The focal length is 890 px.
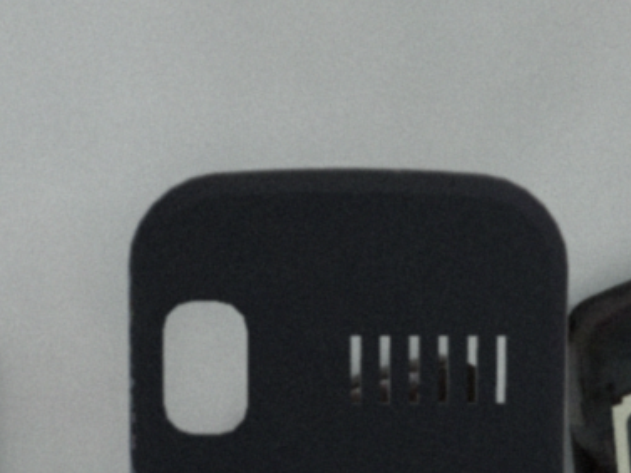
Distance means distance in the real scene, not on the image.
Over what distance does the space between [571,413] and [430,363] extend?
0.127 meters

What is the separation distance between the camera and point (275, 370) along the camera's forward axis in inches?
4.07

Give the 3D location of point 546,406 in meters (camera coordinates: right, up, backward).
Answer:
(0.027, -0.020, -0.104)

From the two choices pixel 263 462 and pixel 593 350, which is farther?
pixel 593 350

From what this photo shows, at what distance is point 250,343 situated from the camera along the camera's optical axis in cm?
10.3

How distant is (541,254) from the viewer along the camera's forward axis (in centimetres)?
10.3

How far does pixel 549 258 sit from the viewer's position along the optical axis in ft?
0.339

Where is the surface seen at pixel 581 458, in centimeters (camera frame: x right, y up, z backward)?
(6.5, -5.5, -21.8)

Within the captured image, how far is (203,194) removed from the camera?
0.339 feet

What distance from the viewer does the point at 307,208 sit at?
0.338 feet

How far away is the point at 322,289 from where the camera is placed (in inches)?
4.07

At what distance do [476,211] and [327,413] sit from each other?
29 mm

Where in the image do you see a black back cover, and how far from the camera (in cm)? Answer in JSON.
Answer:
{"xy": [379, 271], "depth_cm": 10.3}

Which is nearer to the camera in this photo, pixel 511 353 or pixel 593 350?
pixel 511 353

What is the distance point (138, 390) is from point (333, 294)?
1.01 inches

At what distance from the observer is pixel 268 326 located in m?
0.103

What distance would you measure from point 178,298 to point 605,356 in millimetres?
137
